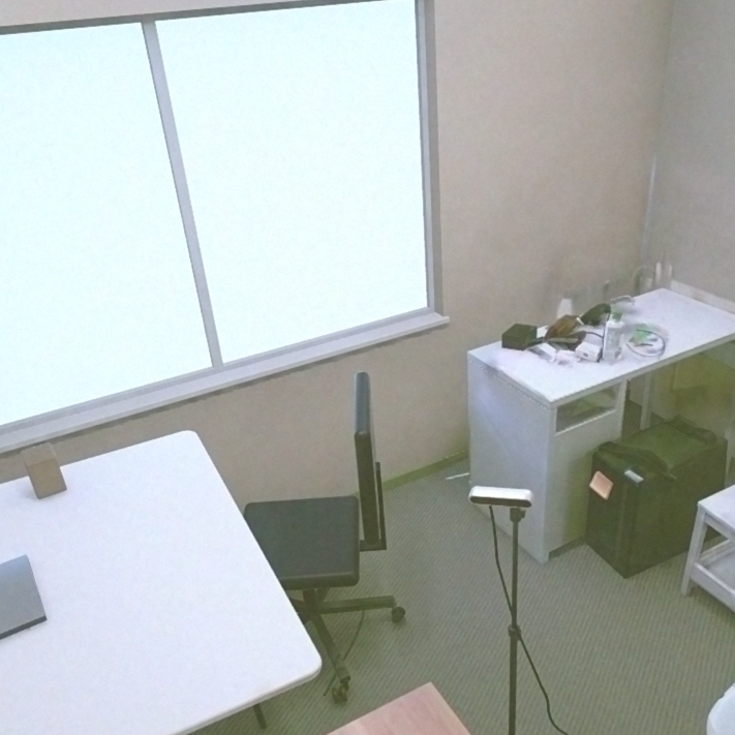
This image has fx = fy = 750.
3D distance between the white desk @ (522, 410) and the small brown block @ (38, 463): 5.4 ft
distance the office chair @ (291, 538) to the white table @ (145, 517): 1.7 ft
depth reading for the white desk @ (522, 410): 9.2 ft
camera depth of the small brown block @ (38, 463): 7.5 ft
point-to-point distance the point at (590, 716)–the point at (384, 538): 2.9 ft
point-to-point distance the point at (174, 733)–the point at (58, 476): 3.5 ft
